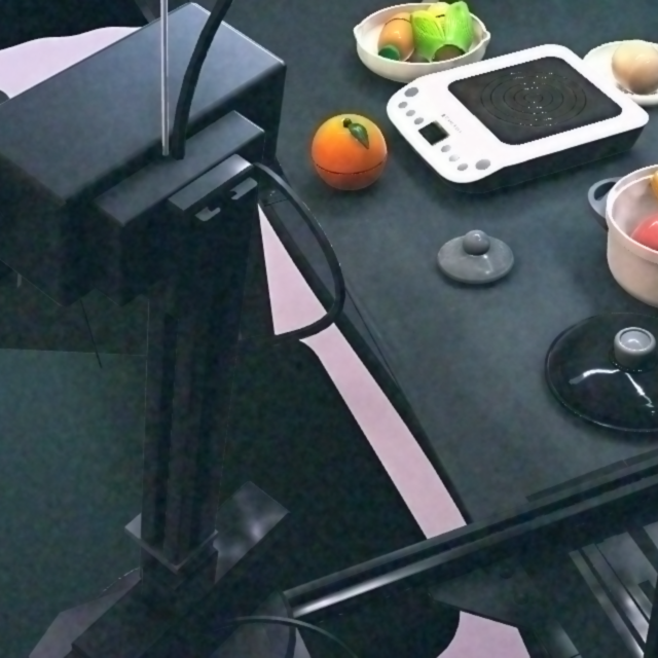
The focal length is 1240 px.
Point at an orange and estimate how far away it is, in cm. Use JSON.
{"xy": [363, 149], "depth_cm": 95.9}
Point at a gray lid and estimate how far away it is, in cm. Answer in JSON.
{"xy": [480, 250], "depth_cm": 89.9}
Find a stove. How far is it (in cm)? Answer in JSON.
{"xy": [552, 105], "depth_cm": 102.6}
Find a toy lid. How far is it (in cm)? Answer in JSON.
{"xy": [648, 388], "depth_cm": 79.6}
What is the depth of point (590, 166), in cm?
101.9
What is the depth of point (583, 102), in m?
1.029
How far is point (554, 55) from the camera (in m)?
1.091
